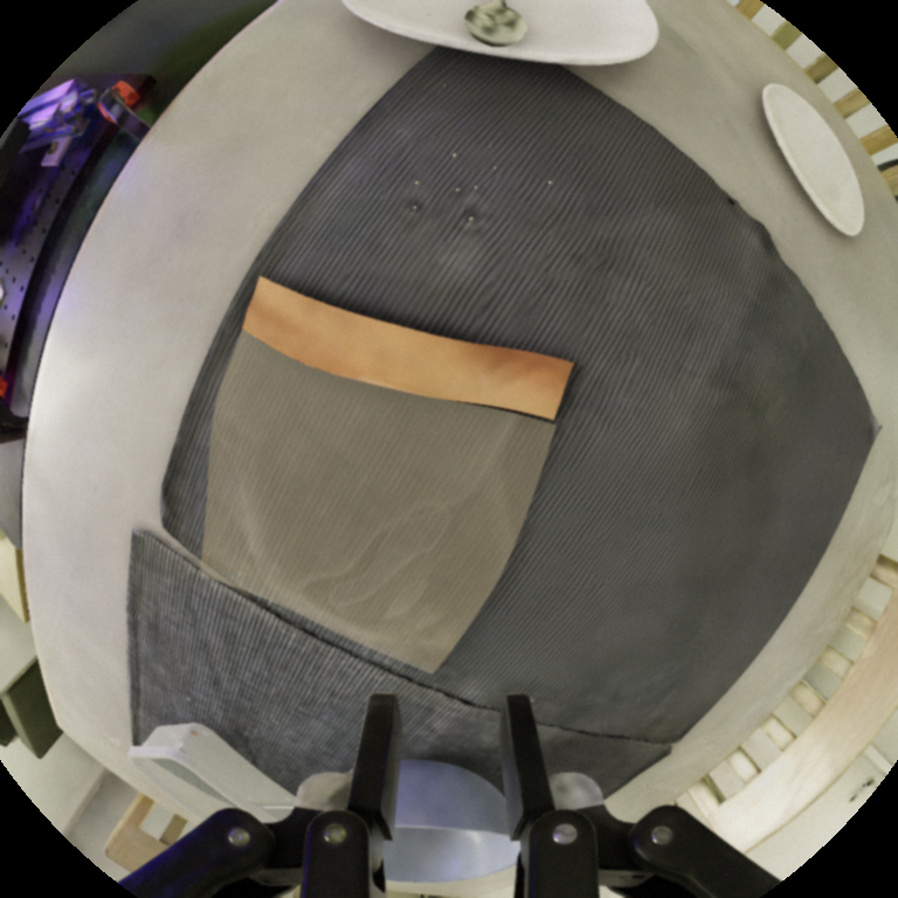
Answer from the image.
Question: Report the distance the spoon @ 503,32 lies ahead of the fingertips along the gripper's heading.
Answer: about 8.2 cm

Question: To line the tool tip up with the point at 25,429, do you move up or down in the image?
Answer: up

Question: How much must you move, and which ways, to put your fingers on the point at 559,764?
Answer: 8.6 cm right, 19.7 cm down, 8.7 cm forward

